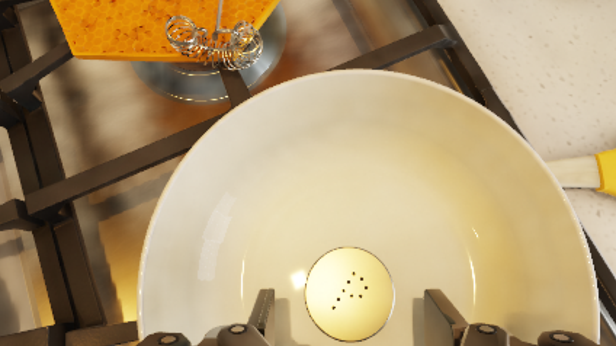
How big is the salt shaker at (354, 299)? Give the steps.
Physical span ≈ 3.1 cm
Endpoints: (316, 261), (383, 328)
Span in the image = sqrt((383 - 316)^2 + (328 - 261)^2) = 95 px
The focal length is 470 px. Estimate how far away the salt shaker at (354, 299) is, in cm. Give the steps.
Depth = focal length * physical span / span in the image = 470 * 3.1 / 95 = 15.3 cm
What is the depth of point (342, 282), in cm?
16.3
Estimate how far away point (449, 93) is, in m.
0.209
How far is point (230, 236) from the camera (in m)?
0.247
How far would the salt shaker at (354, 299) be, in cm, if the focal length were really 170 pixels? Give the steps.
Depth = focal length * physical span / span in the image = 170 * 3.1 / 95 = 5.5 cm
